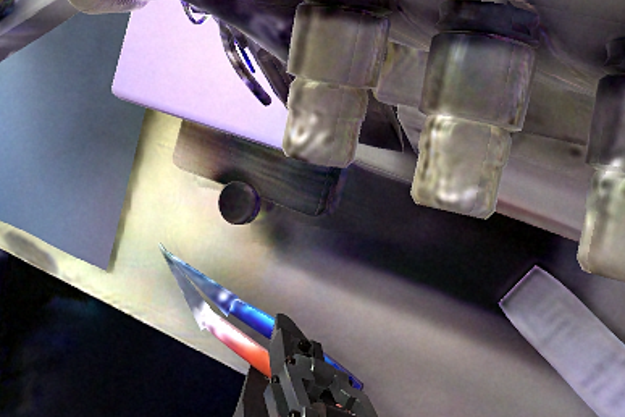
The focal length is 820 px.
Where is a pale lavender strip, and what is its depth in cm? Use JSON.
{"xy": [606, 358], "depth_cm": 33.2}
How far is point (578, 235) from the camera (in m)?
0.289
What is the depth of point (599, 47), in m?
0.170
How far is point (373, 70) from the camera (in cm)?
19.2
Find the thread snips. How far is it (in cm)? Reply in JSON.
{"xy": [181, 272], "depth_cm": 42.3}
